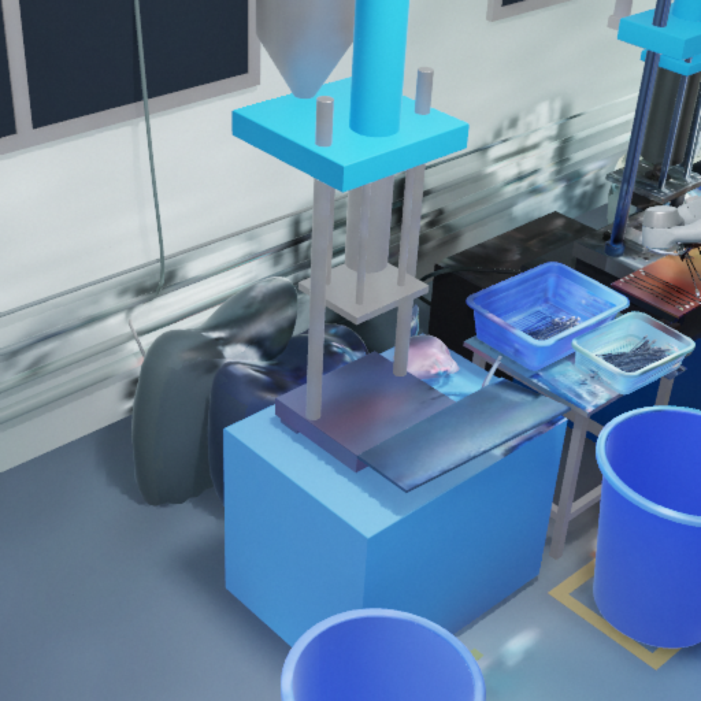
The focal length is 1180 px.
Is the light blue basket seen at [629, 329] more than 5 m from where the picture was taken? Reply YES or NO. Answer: NO.
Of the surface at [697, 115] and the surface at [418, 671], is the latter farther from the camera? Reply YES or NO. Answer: NO.
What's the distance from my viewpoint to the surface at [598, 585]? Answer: 3.61 m.
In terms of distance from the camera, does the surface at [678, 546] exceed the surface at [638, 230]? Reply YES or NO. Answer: NO.
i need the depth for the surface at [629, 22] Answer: 3.67 m.
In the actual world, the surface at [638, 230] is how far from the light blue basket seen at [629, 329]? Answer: 0.46 m.
